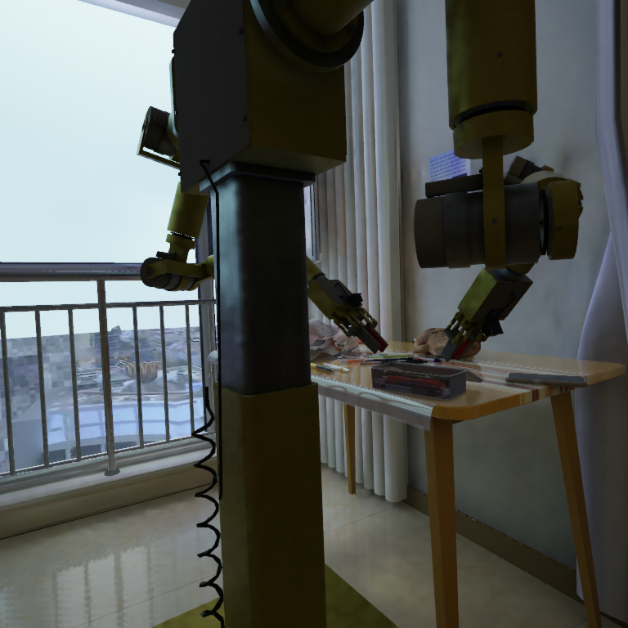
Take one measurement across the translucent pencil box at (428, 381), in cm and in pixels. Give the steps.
Real size ~ 19.2 cm
Edge pixels: (371, 375), (465, 385)
Size in pixels = sqrt((465 - 371)**2 + (385 - 375)**2) = 95 px
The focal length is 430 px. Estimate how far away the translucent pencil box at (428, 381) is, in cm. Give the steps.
Distance from the camera = focal length * real size / size in pixels = 430 * 19.2 / 95 = 86.9 cm
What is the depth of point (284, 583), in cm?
69.2
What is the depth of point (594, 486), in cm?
121.8
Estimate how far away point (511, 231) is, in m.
0.40
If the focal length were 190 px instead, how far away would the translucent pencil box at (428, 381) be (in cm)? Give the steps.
Distance from the camera = focal length * real size / size in pixels = 190 * 19.2 / 95 = 38.4 cm
